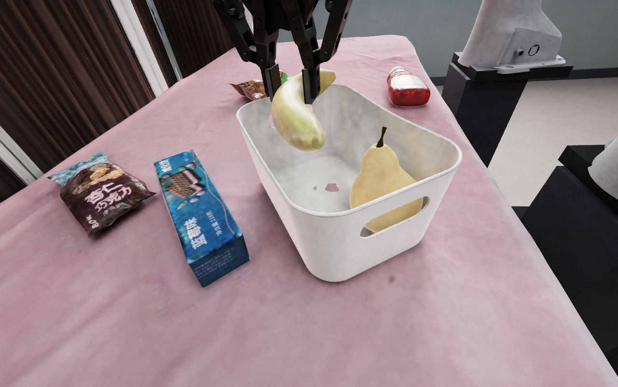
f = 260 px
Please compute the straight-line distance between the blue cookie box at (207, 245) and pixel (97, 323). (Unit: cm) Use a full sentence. The vector from the blue cookie box at (207, 245) to pixel (97, 323) has a length of 12.8 cm.
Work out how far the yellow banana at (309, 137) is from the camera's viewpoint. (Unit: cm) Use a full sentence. The distance between the lens and the yellow banana at (309, 137) is 18.7 cm.
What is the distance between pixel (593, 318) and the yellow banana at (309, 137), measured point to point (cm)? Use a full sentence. Between pixel (593, 318) and the yellow banana at (309, 137), the distance is 49.3 cm.
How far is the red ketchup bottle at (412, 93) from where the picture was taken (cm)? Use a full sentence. Along the camera's viewing axis, the red ketchup bottle at (412, 93) is 51.4 cm out.
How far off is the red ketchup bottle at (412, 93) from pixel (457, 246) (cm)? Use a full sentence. Taking depth into account, pixel (457, 246) and the red ketchup bottle at (412, 93) are 35.2 cm apart.
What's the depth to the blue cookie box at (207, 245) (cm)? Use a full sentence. In camera coordinates, the blue cookie box at (207, 245) has a depth of 25.1 cm.
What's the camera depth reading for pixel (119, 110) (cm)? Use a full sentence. Seen from the camera, pixel (119, 110) lies at a depth of 71.1 cm.
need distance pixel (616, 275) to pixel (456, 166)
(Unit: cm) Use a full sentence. A straight line from pixel (616, 275) to pixel (456, 166) would be 28.3 cm long.
